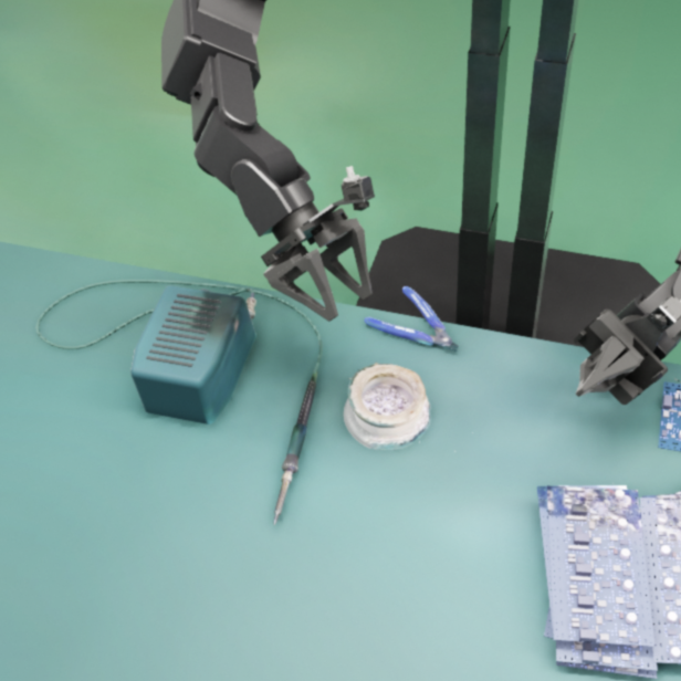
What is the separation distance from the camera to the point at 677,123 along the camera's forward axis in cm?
270.2

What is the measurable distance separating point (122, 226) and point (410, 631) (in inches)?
69.85

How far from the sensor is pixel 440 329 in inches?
52.79

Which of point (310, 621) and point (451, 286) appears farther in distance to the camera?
point (451, 286)

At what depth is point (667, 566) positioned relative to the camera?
1.068 metres

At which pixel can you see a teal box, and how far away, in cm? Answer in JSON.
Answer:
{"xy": [201, 356], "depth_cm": 123.6}

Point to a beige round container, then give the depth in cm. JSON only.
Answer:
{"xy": [370, 384], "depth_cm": 126.8}

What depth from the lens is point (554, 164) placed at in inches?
58.73

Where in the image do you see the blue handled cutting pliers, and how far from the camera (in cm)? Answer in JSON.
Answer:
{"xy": [384, 326], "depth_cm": 135.1}

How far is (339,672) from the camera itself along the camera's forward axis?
105.4 centimetres

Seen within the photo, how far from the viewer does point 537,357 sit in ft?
4.303

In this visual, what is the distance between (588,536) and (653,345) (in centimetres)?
23.8

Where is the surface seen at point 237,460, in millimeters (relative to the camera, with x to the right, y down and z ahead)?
(-133, 154, 1239)

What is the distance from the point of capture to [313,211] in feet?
3.515

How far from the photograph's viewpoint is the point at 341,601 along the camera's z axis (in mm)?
1107

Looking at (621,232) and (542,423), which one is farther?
(621,232)

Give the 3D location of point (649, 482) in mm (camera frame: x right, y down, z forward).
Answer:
(375, 173, 1179)

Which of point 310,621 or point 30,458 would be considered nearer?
point 310,621

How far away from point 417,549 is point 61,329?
621 mm

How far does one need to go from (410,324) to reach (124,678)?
23.71 inches
